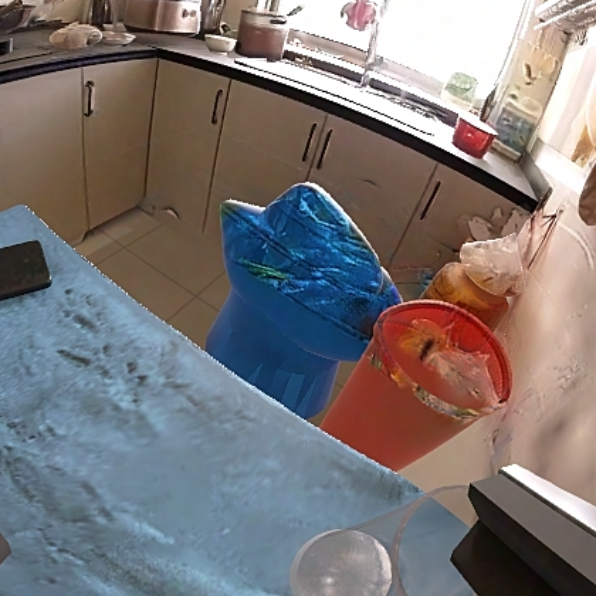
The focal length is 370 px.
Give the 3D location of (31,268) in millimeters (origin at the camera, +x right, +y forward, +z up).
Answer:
(-295, 342, 24)

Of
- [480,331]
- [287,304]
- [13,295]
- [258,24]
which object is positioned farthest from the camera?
[258,24]

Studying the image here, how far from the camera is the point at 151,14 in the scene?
1026 mm

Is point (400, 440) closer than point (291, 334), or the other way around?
point (400, 440)

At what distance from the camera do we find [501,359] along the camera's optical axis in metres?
0.60

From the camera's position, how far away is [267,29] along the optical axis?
1.23 meters

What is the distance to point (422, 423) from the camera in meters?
0.56

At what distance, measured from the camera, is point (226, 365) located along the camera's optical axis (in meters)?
1.08

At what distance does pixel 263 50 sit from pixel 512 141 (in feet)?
3.48

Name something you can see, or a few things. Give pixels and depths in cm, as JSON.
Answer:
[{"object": "clear mug", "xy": [410, 588], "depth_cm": 21.7}, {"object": "red bucket", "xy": [425, 376], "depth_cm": 70.2}, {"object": "red container", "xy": [466, 129], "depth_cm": 96.8}, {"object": "tall translucent container", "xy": [535, 85], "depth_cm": 99.7}, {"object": "pot", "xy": [270, 31], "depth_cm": 124.5}]

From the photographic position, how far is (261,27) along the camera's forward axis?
1.23 metres

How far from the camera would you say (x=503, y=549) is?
0.05 metres

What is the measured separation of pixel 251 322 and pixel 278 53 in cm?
117.9

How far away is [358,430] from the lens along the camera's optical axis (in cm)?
67.2

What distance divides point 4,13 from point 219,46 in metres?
0.84

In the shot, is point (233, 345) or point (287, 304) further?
point (233, 345)

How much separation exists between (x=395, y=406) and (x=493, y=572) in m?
0.55

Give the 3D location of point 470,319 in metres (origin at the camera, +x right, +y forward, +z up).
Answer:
(0.322, 0.650, -0.049)
